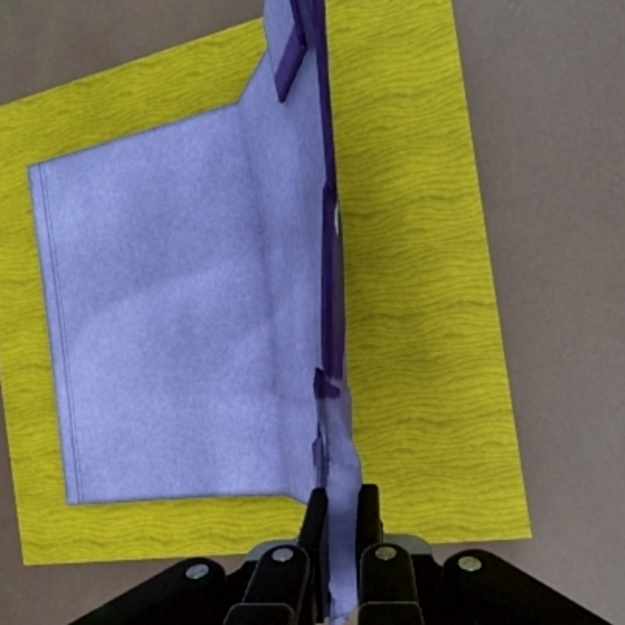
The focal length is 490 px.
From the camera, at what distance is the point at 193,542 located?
40.0 cm

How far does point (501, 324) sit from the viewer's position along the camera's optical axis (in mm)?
405

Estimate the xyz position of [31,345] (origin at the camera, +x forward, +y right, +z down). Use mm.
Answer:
(467, -252, 32)

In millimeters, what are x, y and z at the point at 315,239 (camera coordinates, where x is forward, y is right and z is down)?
(305, 3, -43)

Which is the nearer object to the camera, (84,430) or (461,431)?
(461,431)

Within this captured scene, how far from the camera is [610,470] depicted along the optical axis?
367 mm

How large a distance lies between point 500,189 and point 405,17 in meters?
0.148

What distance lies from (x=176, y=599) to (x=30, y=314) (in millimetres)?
438

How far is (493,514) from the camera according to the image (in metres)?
0.326

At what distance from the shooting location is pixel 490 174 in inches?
16.50

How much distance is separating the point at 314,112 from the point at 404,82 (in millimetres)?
126

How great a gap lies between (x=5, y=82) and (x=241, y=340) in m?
0.439

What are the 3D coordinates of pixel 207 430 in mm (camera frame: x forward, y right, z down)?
(398, -84, 97)

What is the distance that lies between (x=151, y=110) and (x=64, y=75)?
0.198 metres

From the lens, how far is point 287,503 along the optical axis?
37.6cm

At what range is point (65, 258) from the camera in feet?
1.495

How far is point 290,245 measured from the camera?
13.88 inches

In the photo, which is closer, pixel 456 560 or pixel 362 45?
pixel 456 560

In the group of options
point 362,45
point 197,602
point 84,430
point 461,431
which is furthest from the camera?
point 84,430

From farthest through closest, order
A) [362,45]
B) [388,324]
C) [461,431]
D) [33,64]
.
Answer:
[33,64] > [362,45] > [388,324] > [461,431]

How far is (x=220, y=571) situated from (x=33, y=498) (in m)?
0.433

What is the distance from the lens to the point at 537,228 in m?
0.403

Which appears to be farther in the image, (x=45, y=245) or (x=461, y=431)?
(x=45, y=245)
